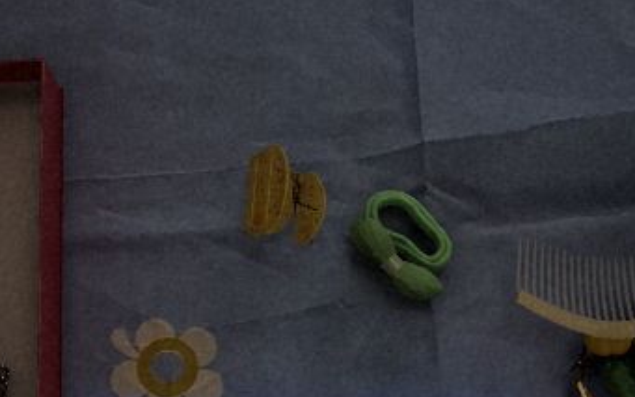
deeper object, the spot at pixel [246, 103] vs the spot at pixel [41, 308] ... spot at pixel [246, 103]
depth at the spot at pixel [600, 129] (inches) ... 15.6
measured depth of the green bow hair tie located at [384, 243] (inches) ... 14.4
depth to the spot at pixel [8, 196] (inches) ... 15.8
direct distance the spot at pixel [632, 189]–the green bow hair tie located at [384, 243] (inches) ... 4.8
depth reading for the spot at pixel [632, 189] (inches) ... 15.4
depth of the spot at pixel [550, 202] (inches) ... 15.3
